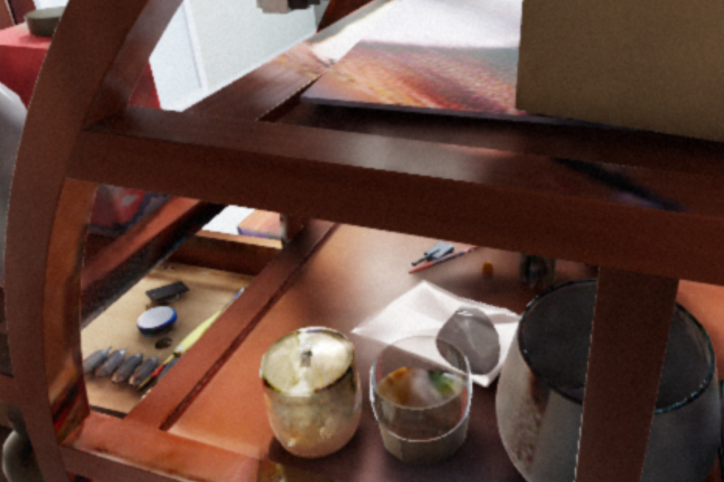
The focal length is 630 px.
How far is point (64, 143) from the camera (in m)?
0.28
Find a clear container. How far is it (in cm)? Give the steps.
Position in the image: (414, 372)
Edge pixels: (421, 336), (421, 464)
Apparent size = 464 - 336 = 128 px
Actual size: about 8.1 cm
Depth = focal length * actual size / apparent size = 630 * 8.1 / 128 = 39.9 cm
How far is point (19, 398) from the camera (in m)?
0.41
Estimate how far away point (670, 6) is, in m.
0.24
